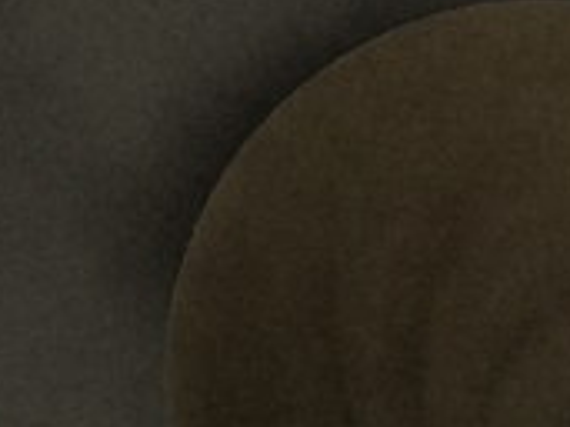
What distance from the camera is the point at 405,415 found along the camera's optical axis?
10.1cm

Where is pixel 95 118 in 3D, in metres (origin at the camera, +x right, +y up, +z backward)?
(-0.017, 0.008, -0.141)

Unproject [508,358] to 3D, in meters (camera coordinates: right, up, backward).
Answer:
(0.014, -0.009, -0.099)

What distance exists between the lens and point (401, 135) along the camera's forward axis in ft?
0.35

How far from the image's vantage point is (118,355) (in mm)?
147

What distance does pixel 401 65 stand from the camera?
0.11 metres

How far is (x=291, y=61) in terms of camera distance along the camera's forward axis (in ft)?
0.45

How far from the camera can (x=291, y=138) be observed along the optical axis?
4.48 inches

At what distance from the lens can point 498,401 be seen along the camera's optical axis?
3.89 inches

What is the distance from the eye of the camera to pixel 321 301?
105 millimetres

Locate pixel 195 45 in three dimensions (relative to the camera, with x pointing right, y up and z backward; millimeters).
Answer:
(-8, 15, -138)

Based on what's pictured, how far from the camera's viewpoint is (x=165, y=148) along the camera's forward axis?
5.56 inches
